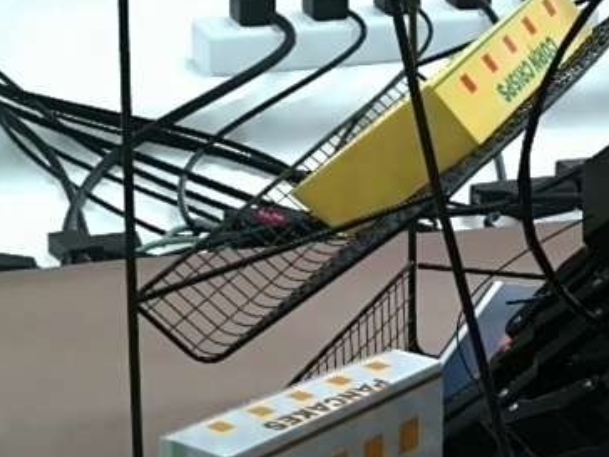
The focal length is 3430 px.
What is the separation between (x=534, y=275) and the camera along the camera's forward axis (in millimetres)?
1776

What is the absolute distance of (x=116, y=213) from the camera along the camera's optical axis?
83.69 inches

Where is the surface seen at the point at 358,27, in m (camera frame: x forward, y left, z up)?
(2.480, -0.039, 0.145)

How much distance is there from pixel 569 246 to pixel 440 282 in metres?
0.099

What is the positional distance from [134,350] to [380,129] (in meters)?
0.194

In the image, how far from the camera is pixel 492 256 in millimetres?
2016

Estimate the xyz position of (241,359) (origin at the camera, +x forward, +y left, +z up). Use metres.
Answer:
(1.854, 0.034, -0.070)

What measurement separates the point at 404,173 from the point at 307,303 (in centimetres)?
39.7

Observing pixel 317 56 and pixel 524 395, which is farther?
pixel 317 56

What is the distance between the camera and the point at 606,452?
5.274 feet

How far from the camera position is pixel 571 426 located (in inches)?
58.67

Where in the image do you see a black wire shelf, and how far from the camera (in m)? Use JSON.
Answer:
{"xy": [437, 186], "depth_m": 1.347}

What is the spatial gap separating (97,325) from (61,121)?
0.467m

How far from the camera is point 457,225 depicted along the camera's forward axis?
212.3 centimetres

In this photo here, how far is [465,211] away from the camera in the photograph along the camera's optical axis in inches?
82.74

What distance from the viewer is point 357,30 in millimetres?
2480
